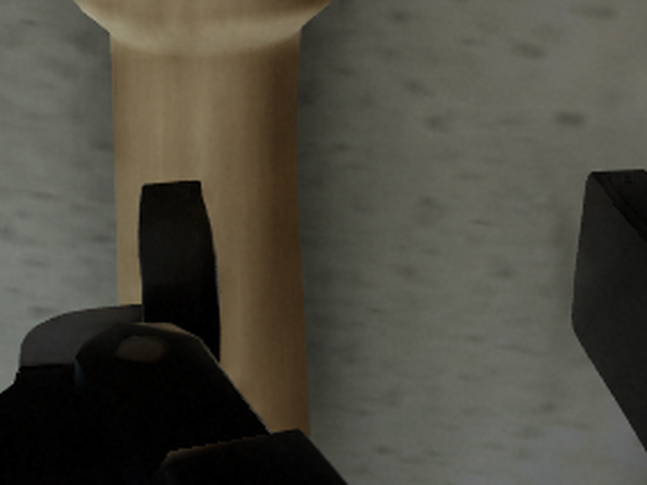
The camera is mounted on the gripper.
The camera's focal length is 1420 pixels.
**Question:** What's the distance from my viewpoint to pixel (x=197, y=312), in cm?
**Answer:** 13.4 cm

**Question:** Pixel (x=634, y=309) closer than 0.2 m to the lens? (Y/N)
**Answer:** Y

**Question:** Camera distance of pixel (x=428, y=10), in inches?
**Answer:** 9.2 in

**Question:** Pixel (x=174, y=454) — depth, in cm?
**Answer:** 10.2 cm

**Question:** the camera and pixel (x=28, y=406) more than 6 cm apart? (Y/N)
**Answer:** Y

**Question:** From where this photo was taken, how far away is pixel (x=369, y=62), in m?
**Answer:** 0.236 m

